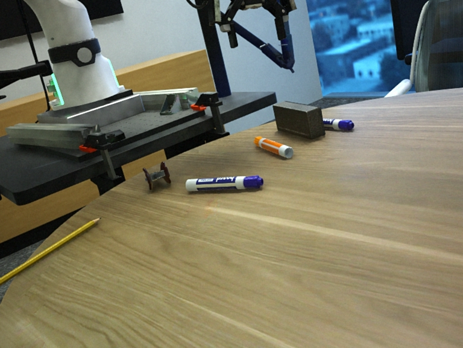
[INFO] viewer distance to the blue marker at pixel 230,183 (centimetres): 69.4
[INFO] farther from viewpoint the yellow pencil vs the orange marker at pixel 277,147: orange marker
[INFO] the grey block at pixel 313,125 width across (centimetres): 5.5
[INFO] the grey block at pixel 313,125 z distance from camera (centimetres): 83.3
